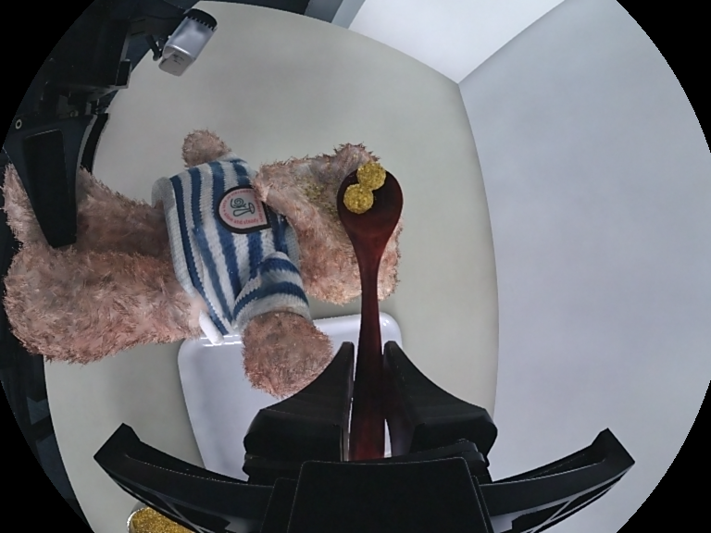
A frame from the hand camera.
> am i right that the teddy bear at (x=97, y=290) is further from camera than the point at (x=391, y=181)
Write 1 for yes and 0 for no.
0
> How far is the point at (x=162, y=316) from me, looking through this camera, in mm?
106
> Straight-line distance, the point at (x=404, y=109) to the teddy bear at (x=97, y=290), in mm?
511
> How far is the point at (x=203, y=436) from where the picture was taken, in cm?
19.3
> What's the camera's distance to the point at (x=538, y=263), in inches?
14.2
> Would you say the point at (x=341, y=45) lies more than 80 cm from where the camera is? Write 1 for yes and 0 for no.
0
